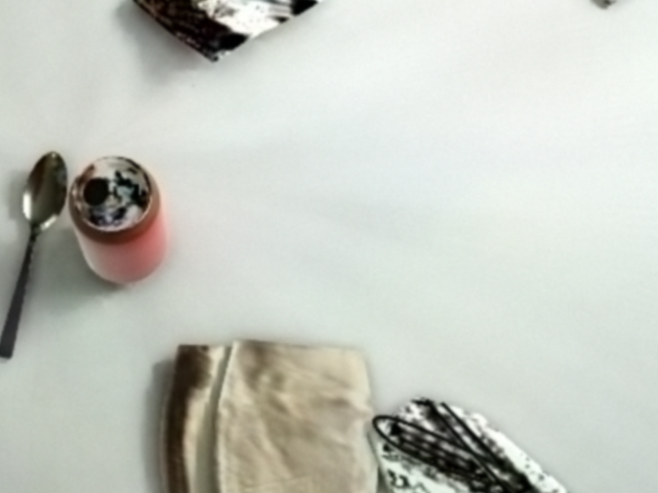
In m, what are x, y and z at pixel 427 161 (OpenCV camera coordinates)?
(0.077, -0.067, 1.217)

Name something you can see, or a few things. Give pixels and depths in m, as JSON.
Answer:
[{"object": "flat beige square", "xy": [288, 463], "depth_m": 1.132}, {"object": "speckled packet", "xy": [476, 463], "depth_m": 1.143}]

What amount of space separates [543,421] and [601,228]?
0.16 metres

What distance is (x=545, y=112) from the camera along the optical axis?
1.23 m

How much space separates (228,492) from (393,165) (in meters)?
0.29

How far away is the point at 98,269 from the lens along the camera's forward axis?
1151mm

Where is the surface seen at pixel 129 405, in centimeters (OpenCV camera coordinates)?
(-14.8, 11.8, 115.0)

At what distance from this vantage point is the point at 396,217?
3.945 feet

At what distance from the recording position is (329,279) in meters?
1.19

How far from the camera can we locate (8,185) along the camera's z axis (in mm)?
1198

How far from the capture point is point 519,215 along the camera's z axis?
120.7cm

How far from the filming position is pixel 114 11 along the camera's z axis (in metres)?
1.25

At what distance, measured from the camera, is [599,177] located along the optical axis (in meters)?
1.22

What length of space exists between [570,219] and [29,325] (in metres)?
0.42

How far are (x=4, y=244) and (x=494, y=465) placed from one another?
0.40m
